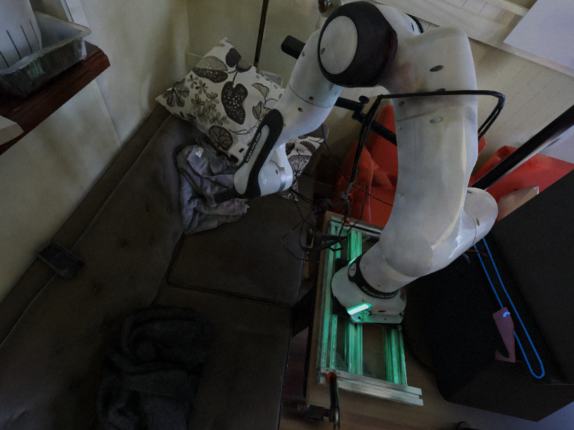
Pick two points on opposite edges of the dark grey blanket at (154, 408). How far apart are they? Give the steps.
Real span ≈ 26.4 cm
Edges: (98, 392), (190, 418)
Span in the image = sqrt((190 - 98)^2 + (418 - 392)^2) = 96 px
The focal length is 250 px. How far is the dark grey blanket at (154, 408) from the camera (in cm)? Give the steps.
Depth = focal length * real span / span in the image = 250 * 26.4 / 96 = 68.8 cm
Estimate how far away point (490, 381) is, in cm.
60.1
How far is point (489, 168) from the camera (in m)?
1.40
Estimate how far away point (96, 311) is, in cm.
72.8
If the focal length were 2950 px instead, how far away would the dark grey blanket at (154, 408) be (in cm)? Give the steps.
Depth = focal length * real span / span in the image = 2950 * 26.4 / 96 = 811.2 cm
